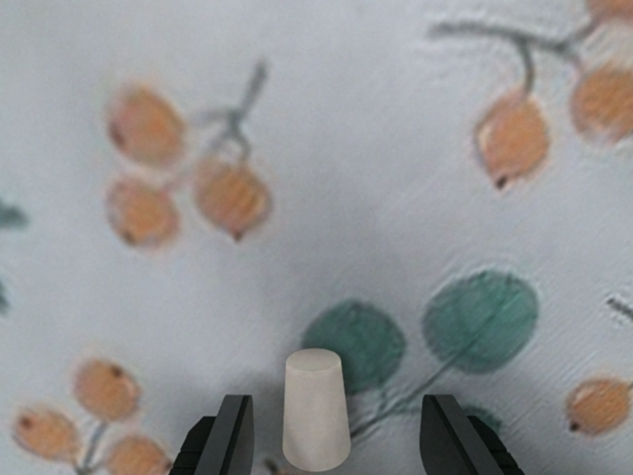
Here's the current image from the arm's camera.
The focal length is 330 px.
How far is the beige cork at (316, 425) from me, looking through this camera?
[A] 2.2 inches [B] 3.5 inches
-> [B] 3.5 inches
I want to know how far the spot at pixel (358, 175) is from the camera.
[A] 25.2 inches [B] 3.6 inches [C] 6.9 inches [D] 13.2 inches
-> [B] 3.6 inches
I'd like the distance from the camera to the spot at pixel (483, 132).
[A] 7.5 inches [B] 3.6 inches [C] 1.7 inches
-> [B] 3.6 inches
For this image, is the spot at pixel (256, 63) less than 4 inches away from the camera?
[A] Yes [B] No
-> [A] Yes
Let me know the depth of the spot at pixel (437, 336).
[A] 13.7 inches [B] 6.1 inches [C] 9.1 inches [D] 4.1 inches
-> [D] 4.1 inches
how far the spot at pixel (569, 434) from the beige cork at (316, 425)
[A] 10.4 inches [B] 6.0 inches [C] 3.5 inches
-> [C] 3.5 inches
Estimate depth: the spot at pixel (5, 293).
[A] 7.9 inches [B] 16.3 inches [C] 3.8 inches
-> [C] 3.8 inches
